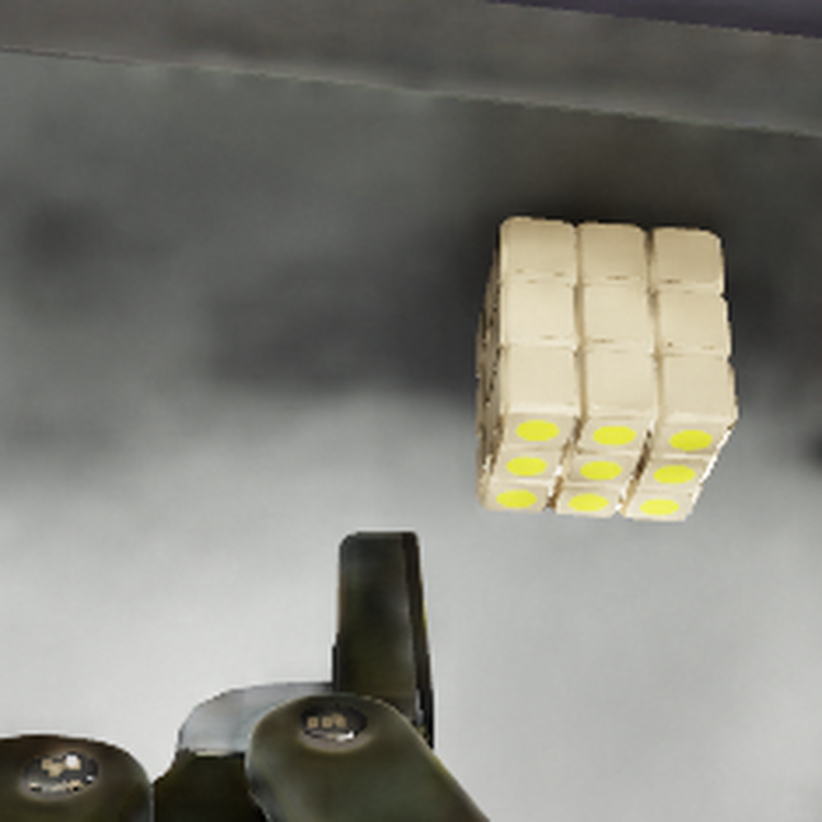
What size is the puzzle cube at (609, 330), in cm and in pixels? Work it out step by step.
Physical size ≈ 4.2 cm
Edges: (597, 516), (616, 224)
Size in pixels = √((616 - 597)² + (516 - 224)²) = 293 px
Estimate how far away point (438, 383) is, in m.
0.27
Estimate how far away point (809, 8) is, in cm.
24.2
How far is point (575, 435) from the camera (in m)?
0.22
